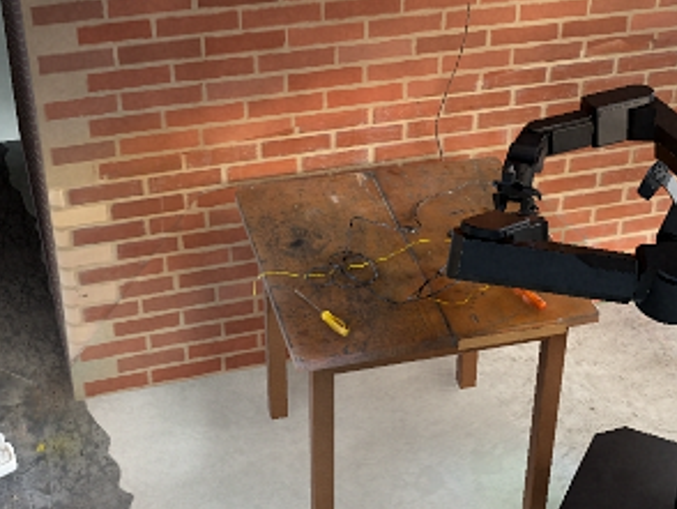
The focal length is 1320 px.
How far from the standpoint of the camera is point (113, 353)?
3678 mm

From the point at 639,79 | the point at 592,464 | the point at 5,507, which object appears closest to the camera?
the point at 592,464

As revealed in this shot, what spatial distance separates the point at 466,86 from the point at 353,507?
1.146 meters

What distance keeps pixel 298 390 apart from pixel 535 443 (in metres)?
0.836

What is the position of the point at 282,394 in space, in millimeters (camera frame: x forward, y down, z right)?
(3631, 383, -153)

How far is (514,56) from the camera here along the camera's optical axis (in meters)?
3.508

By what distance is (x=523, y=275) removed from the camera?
2.342 m

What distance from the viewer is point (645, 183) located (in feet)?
8.152

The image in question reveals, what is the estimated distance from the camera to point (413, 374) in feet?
12.594

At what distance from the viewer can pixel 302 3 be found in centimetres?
324.5

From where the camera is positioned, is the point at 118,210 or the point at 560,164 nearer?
the point at 118,210

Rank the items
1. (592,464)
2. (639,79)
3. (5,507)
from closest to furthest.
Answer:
(592,464)
(5,507)
(639,79)

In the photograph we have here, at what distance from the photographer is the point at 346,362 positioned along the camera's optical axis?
2.801m

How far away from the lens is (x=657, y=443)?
3.224m

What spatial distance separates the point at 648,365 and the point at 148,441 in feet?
4.809

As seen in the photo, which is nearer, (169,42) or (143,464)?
(169,42)

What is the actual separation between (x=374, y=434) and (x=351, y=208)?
715 mm

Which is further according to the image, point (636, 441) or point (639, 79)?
point (639, 79)

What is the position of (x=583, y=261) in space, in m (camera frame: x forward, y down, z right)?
(2.336, 0.012, 0.438)

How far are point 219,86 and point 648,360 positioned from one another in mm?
1540

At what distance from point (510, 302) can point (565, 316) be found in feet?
0.421

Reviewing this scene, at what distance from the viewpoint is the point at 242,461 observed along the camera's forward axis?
3539 mm

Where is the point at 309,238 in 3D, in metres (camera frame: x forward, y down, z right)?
(3.149, -0.038, -0.068)
